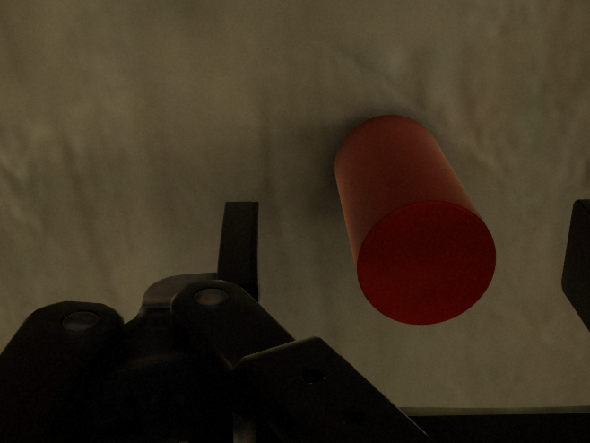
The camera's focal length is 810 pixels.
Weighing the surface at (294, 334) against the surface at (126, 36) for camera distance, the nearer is the surface at (126, 36).
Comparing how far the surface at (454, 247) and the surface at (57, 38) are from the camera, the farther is the surface at (57, 38).
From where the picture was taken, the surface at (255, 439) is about 10.0 cm away.
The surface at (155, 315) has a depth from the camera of 12.8 cm.
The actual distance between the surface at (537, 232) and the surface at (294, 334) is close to 7.8 cm.
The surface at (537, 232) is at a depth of 23.4 cm.
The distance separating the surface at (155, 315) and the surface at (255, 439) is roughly 3.4 cm.
